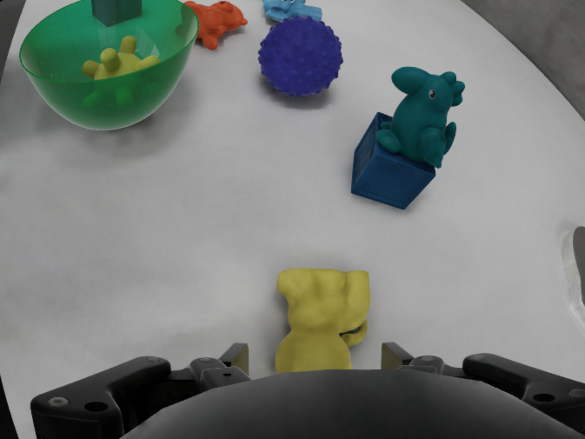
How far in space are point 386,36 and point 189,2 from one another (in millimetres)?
330

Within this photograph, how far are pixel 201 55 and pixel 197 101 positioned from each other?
0.276ft

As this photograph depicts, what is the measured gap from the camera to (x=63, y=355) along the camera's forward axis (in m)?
0.167

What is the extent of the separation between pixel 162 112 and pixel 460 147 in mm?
342

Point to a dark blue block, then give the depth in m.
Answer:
[393, 177], 0.264 m

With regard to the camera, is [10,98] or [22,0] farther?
[22,0]

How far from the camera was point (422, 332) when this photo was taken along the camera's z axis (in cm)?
23.8

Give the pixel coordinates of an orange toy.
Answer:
(225,14)

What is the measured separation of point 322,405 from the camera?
2.3 cm

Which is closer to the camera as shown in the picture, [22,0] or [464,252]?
[464,252]

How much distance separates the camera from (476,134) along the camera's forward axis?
16.08 inches

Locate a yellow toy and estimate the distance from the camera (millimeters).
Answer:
(318, 345), 175 millimeters

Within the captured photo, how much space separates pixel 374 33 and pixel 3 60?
0.960m

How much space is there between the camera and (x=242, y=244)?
0.239 m

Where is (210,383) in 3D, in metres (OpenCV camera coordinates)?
(-0.021, 0.042, 0.077)

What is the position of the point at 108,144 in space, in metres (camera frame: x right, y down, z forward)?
(-0.157, -0.063, 0.253)

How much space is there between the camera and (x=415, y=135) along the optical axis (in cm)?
23.3

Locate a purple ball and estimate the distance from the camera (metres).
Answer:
(299, 65), 0.285 metres

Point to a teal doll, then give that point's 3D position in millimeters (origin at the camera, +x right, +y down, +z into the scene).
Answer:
(418, 129), at (92, -66, 230)

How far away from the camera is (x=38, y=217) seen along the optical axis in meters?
0.205

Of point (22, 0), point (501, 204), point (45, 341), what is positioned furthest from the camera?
point (22, 0)

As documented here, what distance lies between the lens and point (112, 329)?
7.29 inches

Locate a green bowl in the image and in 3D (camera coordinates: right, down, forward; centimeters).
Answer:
(156, 34), at (-13.4, -18.0, 27.8)
